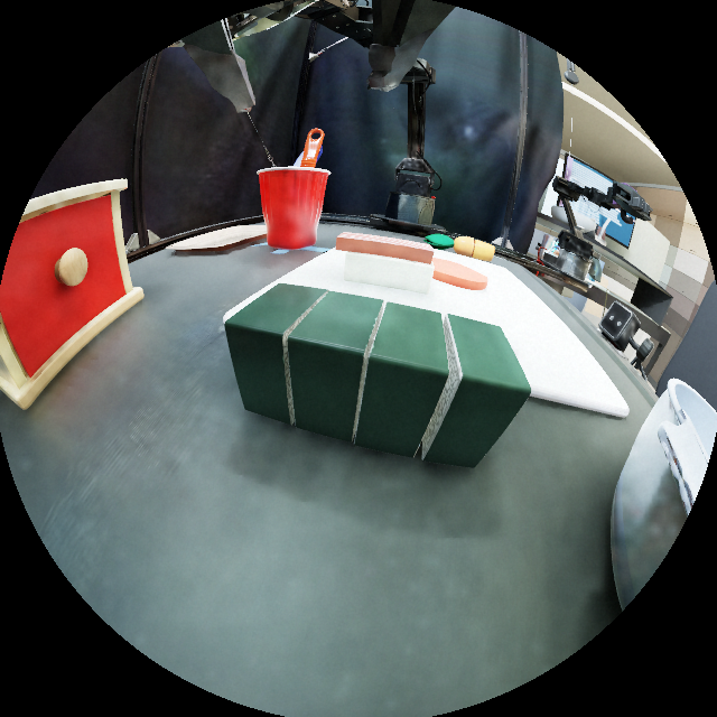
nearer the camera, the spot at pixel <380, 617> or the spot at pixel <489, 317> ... the spot at pixel <380, 617>
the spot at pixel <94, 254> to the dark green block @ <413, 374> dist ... 0.225 m
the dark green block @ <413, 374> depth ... 0.059 m
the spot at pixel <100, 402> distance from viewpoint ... 0.074 m
